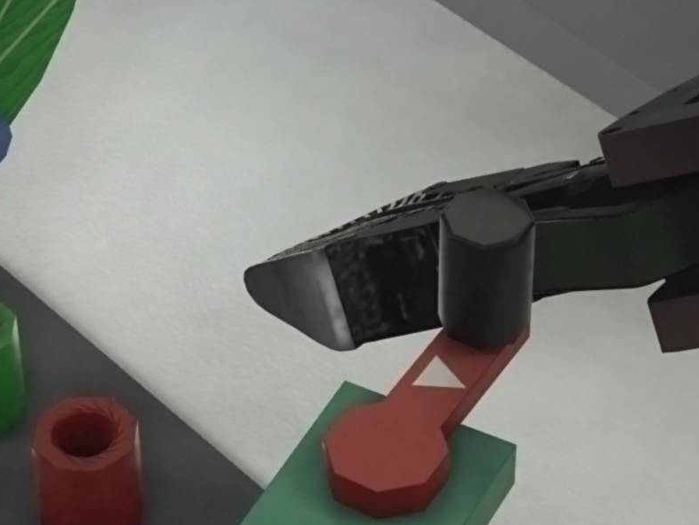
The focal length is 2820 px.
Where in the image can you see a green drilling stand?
(344, 497)

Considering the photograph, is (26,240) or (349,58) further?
(349,58)

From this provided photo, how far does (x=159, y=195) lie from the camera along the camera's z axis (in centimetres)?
104.2

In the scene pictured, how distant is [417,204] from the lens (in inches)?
29.07

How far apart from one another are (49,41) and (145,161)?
0.168 m

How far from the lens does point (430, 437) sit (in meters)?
0.569

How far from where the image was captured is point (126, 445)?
0.885 metres

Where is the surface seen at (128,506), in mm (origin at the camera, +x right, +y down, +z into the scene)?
(-70, 78, 898)

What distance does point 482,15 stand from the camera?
235.3cm

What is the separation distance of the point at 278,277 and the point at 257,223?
0.295 meters

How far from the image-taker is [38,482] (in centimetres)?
89.5

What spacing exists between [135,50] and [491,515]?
55.3 centimetres

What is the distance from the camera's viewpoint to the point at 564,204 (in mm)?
699

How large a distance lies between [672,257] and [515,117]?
1.368 feet

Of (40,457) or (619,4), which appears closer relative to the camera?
(40,457)

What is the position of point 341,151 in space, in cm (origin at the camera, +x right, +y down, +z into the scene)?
(-0.3, -4.2, 105.9)

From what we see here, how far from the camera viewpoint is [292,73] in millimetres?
1093

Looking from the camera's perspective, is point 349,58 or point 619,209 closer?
point 619,209
